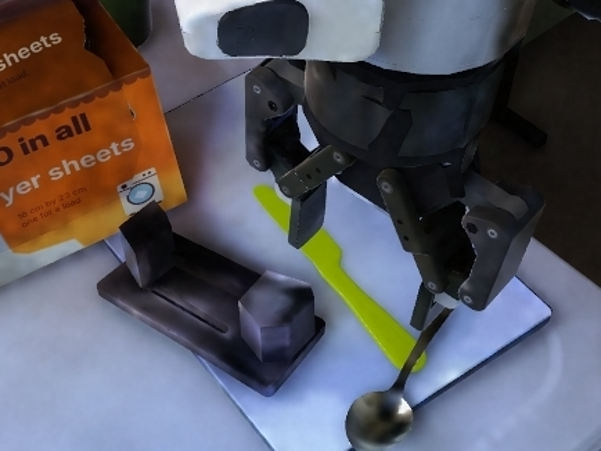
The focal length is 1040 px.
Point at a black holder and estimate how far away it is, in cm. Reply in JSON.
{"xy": [180, 269], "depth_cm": 65.7}
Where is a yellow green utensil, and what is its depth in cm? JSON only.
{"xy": [333, 271], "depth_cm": 65.5}
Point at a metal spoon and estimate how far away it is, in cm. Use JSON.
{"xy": [391, 418], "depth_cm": 59.6}
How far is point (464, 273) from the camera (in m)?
0.460
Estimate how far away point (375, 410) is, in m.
0.599
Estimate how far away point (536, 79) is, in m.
2.095
